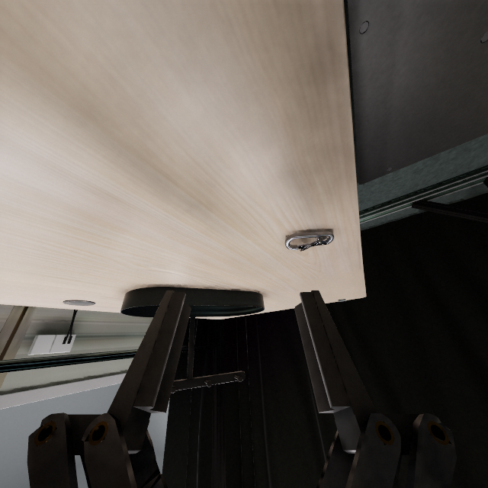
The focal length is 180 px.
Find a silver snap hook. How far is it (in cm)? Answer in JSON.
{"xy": [329, 234], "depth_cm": 17.3}
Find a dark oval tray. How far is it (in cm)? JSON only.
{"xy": [240, 300], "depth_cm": 35.2}
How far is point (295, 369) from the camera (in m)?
1.34
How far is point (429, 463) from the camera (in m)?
0.06
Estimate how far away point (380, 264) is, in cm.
125.3
